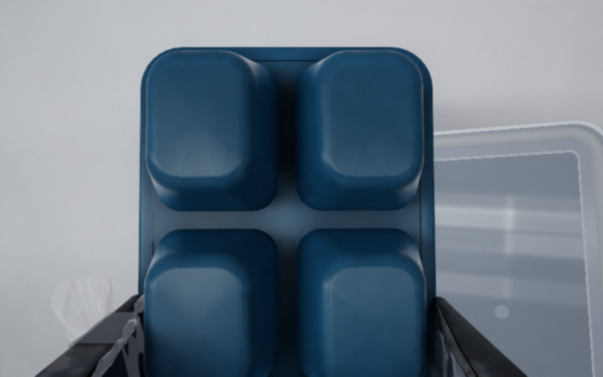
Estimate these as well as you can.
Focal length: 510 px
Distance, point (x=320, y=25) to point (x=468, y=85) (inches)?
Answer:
approx. 2.3 inches
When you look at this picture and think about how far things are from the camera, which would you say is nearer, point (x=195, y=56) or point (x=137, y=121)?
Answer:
point (x=195, y=56)
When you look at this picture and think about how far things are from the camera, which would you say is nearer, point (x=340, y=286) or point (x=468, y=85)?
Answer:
point (x=340, y=286)
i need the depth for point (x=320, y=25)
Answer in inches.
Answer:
approx. 7.5 inches
